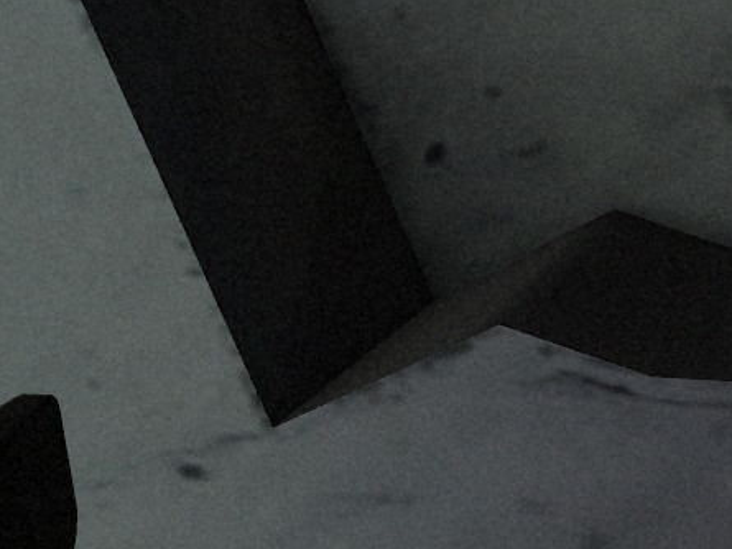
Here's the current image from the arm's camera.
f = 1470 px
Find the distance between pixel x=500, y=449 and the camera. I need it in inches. 16.1 inches
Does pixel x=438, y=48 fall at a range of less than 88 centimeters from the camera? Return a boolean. true
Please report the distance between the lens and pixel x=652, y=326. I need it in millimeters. 424 millimeters
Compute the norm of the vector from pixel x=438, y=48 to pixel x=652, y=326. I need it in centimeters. 16.0 centimeters
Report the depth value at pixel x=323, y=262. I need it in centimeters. 49.4 centimeters
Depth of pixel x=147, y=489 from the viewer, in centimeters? 45.4 centimeters
